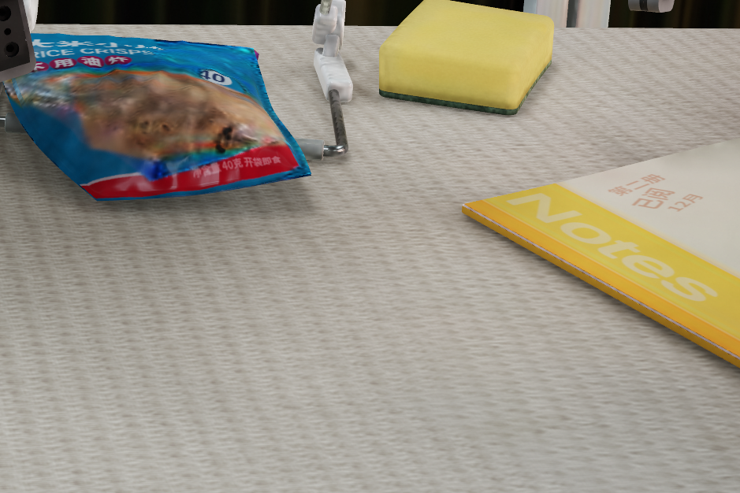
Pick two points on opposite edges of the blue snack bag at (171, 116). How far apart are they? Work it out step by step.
Physical span ≈ 11.3 cm
Edge pixels: (17, 116), (277, 116)
Span in the image = 277 - 17 = 260 px
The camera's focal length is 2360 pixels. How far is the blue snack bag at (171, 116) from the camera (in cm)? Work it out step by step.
Depth = focal length × physical span / span in the image = 2360 × 11.3 / 260 = 102.6 cm
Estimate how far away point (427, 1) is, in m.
1.222
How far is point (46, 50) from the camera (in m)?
1.088
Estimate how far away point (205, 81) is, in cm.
104.1
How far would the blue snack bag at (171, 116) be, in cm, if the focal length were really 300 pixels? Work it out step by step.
Depth = focal length × physical span / span in the image = 300 × 11.3 / 260 = 13.0 cm
